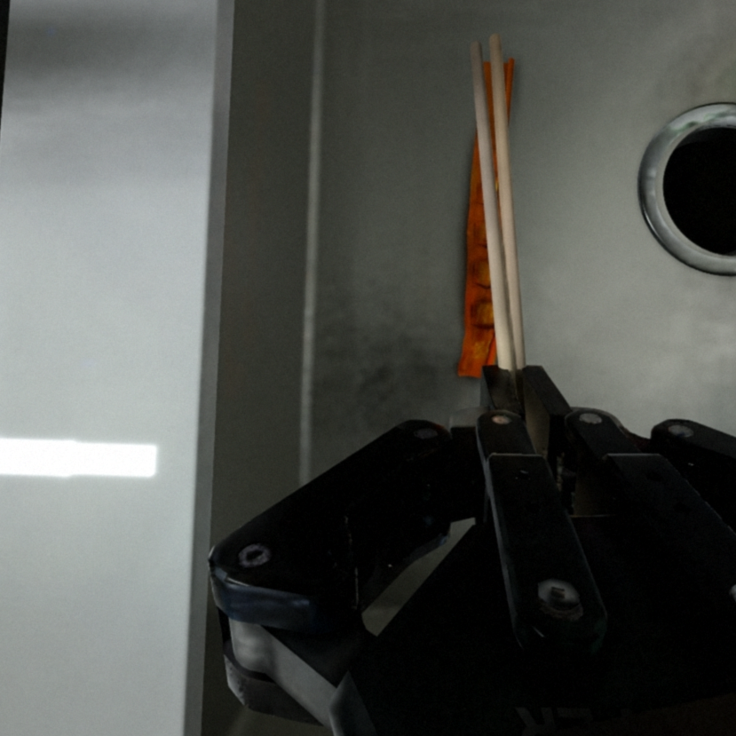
1. Is the thin beige stick at pixel (x=502, y=126) within 1.8 inches of the gripper's line of approach? Write 1 for yes and 0 for no.
0
2. Must the jaws be moved left so they line up with the spot at pixel (x=45, y=339)? Write 1 for yes and 0 for no.
1
3. Approach-axis distance from fingertips to the thin beige stick at pixel (x=502, y=126), please. Use inches.
approximately 2 inches
